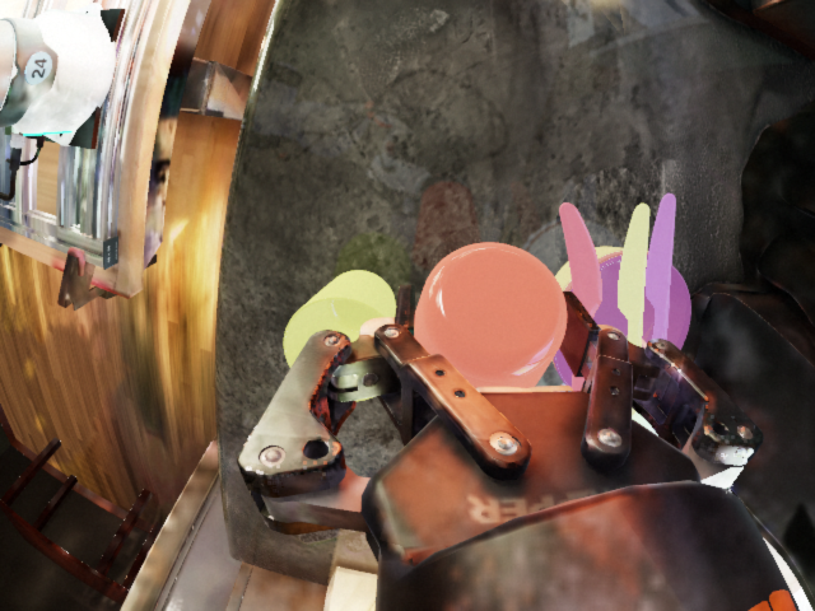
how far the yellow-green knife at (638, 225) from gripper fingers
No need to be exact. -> ~13 cm
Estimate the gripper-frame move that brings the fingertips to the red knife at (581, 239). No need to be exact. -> right by 7 cm, up by 2 cm, forward by 6 cm
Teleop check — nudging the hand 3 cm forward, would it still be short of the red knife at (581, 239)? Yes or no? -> yes
